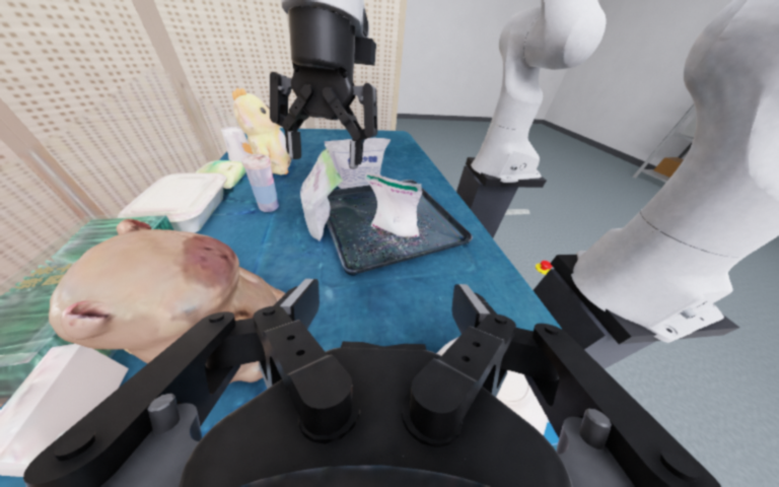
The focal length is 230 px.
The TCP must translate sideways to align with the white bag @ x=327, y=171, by 4.6 inches left.
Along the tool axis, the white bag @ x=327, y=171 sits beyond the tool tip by 12.1 inches.
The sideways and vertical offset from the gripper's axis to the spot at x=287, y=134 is 5.7 inches left and 5.6 inches up.
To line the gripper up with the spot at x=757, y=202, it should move 15.2 inches right and 2.0 inches up.
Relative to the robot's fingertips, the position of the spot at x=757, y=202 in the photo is higher.
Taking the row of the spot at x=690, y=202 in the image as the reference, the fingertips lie below it.
